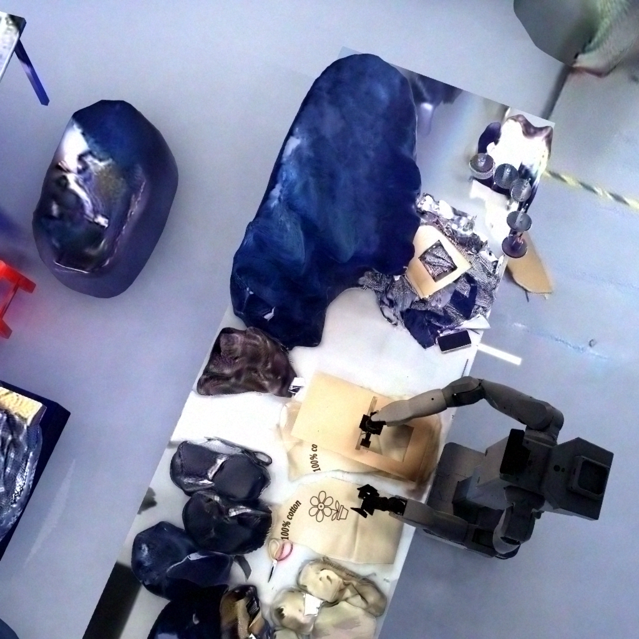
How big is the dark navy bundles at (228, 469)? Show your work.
Real span ~ 45.0 cm
Opposite edges: (169, 466), (268, 471)
Span in the image = sqrt((268 - 169)**2 + (471 - 466)**2) = 99 px
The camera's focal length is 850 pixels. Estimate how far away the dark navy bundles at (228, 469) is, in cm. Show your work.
Depth = focal length * real span / span in the image = 850 * 45.0 / 99 = 386.4 cm
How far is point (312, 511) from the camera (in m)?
3.914
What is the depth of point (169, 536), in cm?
373.7
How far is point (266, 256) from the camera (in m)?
3.962
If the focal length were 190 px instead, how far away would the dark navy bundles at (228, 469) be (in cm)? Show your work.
Depth = focal length * real span / span in the image = 190 * 45.0 / 99 = 86.4 cm
